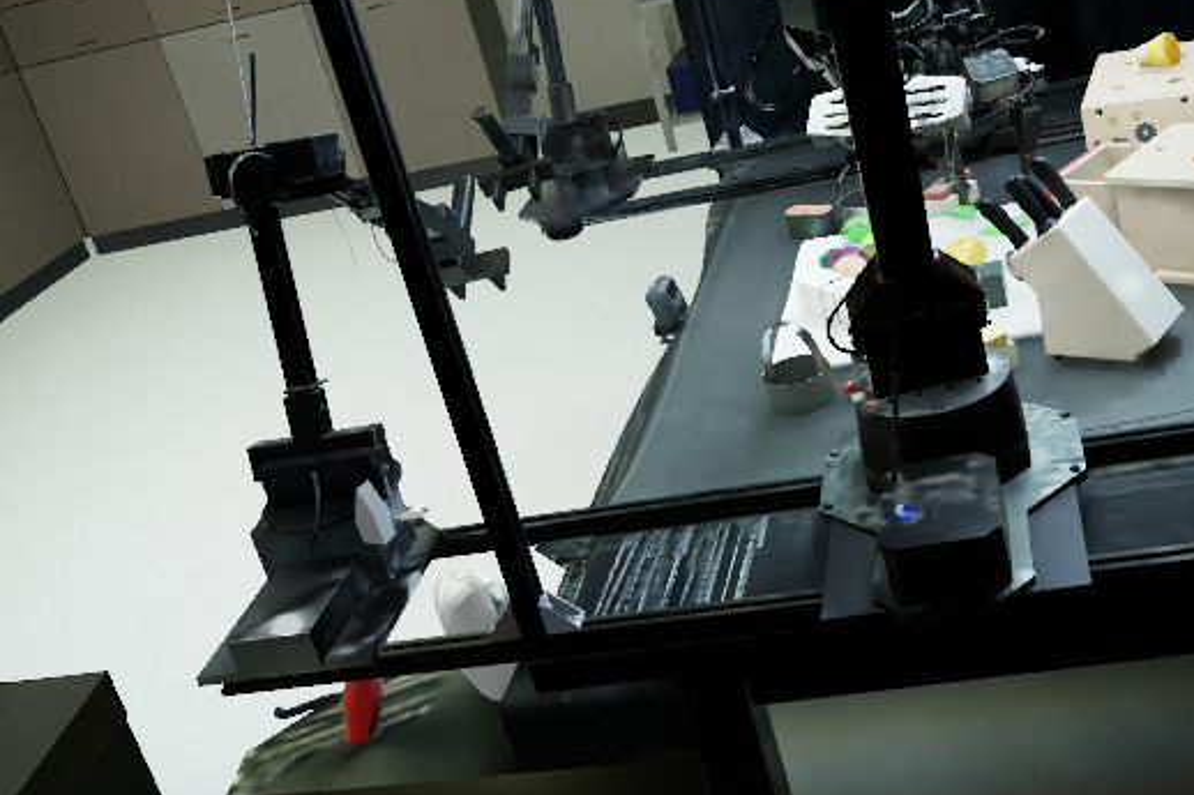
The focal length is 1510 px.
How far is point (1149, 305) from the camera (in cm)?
134.0
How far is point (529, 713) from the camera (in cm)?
127.1
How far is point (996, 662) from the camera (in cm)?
112.6
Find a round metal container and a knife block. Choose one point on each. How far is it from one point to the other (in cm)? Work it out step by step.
Round metal container: pixel (805, 379), depth ≈ 146.3 cm
Knife block: pixel (1079, 291), depth ≈ 133.7 cm
Gap in the image plane ≈ 25.2 cm
Depth gap = 146.3 - 133.7 = 12.6 cm
Straight-line distance = √(gap in the image plane² + depth gap²) = √(25.2² + 12.6²) = 28.2 cm
